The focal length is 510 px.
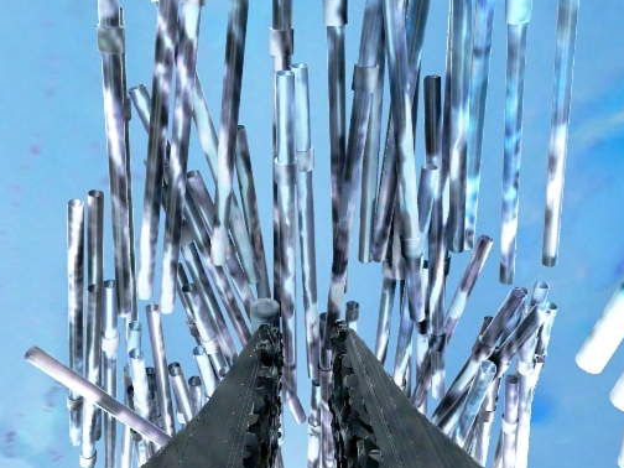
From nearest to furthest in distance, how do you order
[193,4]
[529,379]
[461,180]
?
[193,4] → [461,180] → [529,379]

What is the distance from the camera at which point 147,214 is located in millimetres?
92

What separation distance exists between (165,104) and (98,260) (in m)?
0.041

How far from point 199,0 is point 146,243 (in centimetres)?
4.4

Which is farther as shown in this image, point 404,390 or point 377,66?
point 404,390

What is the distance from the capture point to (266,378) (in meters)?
0.082

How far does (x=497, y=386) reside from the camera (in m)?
0.126

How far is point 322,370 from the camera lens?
12.0cm

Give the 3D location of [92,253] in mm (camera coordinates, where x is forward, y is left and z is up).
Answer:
(105, 46, -4)

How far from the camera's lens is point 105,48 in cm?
8.1

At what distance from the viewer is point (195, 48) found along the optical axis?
8.1 centimetres

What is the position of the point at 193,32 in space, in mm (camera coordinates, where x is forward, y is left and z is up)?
(80, 19, 32)

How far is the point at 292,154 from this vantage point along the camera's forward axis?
8.5cm

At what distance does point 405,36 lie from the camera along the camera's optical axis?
0.250 ft

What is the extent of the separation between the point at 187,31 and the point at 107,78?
1.6 cm

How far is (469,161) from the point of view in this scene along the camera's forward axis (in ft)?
0.327

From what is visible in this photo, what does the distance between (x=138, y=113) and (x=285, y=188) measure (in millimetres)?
30

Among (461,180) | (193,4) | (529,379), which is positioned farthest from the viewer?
(529,379)

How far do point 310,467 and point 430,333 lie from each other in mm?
62

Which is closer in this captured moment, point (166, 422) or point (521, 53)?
point (521, 53)

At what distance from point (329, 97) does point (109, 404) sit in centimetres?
8.1

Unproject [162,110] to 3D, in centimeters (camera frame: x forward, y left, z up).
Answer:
(8.4, 2.5, 2.1)
